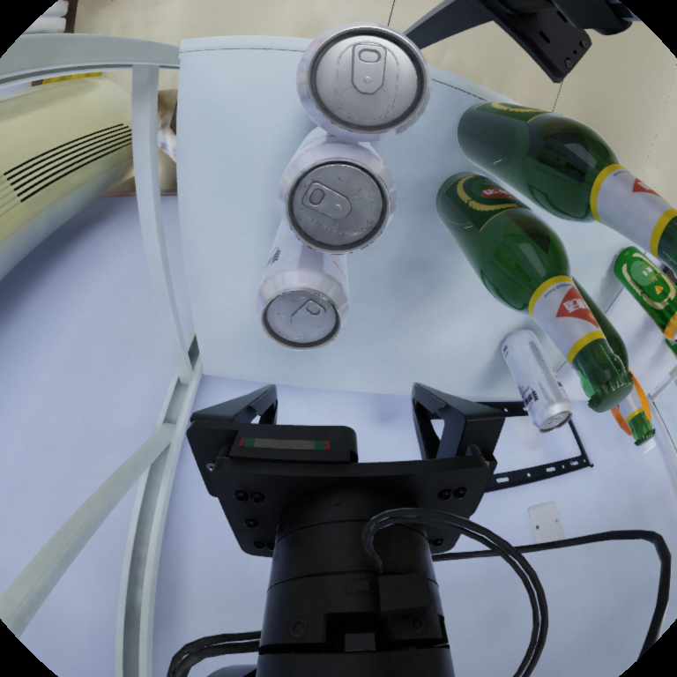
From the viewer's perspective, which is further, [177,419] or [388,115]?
[177,419]

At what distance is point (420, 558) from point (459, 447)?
0.199ft

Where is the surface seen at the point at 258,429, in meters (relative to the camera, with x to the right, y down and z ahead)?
(-0.031, 0.035, 0.111)

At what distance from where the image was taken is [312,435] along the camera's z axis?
10.9cm

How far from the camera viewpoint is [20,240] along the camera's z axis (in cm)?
42.4

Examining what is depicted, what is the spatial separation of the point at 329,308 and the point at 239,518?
135 mm

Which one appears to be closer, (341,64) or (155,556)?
(341,64)

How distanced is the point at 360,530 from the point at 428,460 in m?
0.036

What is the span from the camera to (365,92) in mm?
104

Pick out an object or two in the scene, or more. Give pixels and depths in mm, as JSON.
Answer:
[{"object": "green beer bottle", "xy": [508, 241], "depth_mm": 176}, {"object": "white can", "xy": [364, 65], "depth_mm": 94}, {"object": "rack", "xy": [137, 602], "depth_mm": 223}]

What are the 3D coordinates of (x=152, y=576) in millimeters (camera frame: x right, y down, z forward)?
(-236, 302, 248)

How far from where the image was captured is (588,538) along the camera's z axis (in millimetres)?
107

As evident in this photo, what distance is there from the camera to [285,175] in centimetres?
14.1

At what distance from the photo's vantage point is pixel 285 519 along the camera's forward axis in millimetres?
91

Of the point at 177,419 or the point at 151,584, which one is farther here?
the point at 177,419

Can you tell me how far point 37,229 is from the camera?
486 mm

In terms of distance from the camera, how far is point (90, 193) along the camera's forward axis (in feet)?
2.254

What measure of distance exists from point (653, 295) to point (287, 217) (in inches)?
18.69
